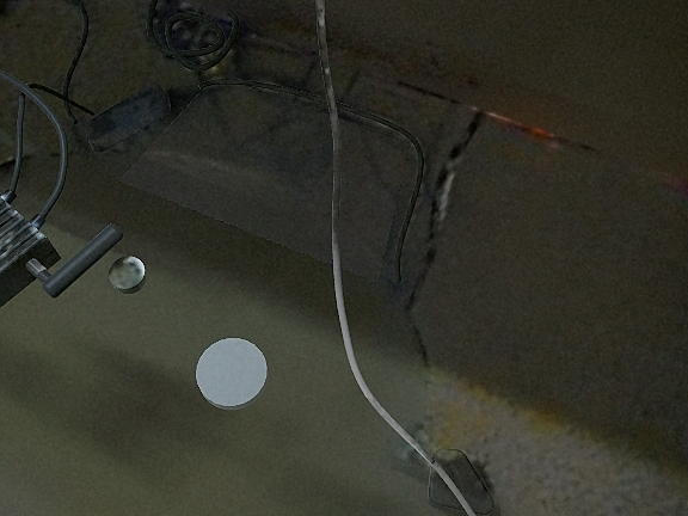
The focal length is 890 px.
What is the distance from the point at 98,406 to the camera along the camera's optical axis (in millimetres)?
1065

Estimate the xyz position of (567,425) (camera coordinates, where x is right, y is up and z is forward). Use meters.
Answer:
(0.264, -0.198, 1.049)

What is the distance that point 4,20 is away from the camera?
4.329ft

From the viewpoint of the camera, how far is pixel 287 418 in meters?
1.06

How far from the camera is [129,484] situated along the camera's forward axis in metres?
1.02

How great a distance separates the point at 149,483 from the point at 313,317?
0.908 feet

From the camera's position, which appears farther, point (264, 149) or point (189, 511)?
point (264, 149)

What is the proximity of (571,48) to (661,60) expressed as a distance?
12.8 centimetres

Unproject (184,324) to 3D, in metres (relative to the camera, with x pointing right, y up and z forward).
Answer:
(-0.199, -0.083, 1.109)

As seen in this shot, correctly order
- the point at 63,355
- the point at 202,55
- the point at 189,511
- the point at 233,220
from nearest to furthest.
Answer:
1. the point at 189,511
2. the point at 63,355
3. the point at 233,220
4. the point at 202,55

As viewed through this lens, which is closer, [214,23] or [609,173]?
[609,173]

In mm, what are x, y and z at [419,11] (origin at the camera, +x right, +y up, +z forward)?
(113, 366, 1319)

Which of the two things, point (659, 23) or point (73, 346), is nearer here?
point (73, 346)

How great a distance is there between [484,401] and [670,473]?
8.87 inches

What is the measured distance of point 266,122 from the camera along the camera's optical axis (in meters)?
1.24

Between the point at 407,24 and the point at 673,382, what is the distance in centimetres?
62.6

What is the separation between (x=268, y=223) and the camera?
1.17 metres

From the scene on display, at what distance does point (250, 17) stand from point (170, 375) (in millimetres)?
558

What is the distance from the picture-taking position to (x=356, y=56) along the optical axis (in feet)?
4.21

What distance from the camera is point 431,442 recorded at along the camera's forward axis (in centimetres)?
104.2

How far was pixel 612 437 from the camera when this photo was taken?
1.04m

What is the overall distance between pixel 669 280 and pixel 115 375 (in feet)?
2.31

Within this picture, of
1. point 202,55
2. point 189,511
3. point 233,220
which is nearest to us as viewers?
point 189,511
